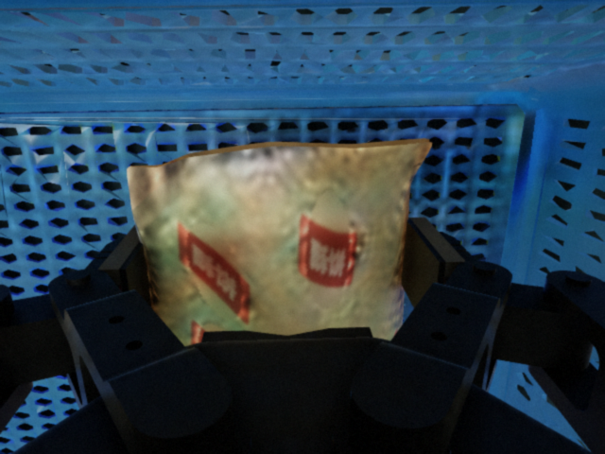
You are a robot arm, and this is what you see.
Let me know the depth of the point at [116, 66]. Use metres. 0.142 m
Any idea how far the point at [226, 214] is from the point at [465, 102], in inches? 4.7 in
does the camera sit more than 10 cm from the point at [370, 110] yes
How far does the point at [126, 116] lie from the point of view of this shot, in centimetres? 17.7 cm
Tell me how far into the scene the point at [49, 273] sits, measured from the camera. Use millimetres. 197 mm
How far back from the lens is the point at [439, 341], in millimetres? 70 mm
